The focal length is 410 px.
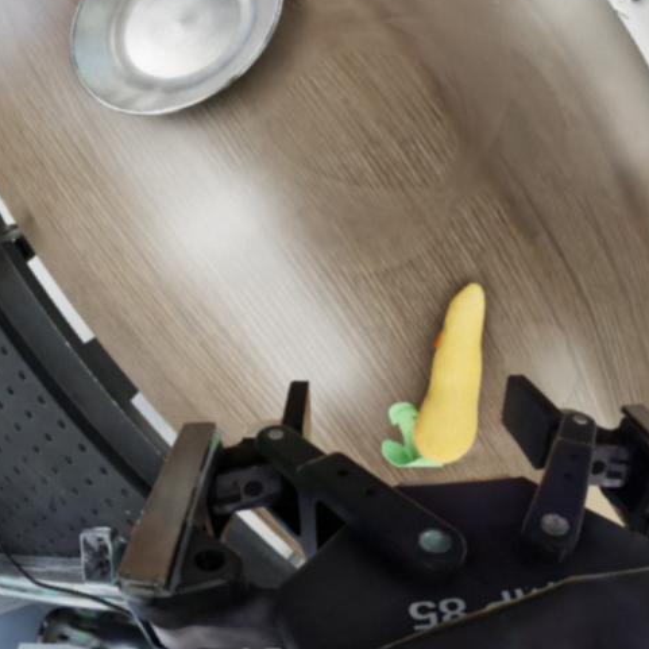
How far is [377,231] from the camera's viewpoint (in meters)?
0.24

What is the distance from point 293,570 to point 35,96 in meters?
0.45

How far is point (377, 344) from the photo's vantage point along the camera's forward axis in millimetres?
262

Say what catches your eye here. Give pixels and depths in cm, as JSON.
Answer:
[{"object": "silver pan", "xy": [159, 18], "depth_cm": 20.2}]

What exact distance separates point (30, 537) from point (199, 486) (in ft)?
1.38

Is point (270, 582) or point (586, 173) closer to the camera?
point (586, 173)

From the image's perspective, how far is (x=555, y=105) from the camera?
21.1 cm

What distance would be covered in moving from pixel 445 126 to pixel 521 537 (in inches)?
8.81

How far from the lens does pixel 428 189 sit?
0.23 meters

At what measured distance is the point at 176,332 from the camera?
0.27 m

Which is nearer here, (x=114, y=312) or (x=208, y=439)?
(x=208, y=439)

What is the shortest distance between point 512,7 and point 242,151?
0.657 feet

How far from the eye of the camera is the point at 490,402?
0.27m

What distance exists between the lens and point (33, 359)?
10.53 inches

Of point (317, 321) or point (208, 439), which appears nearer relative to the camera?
point (208, 439)

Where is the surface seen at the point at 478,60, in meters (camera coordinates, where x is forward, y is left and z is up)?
(0.206, -0.094, 0.163)

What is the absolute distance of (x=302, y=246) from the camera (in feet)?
0.81

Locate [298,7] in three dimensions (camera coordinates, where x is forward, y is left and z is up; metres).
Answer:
(0.201, 0.014, 0.194)
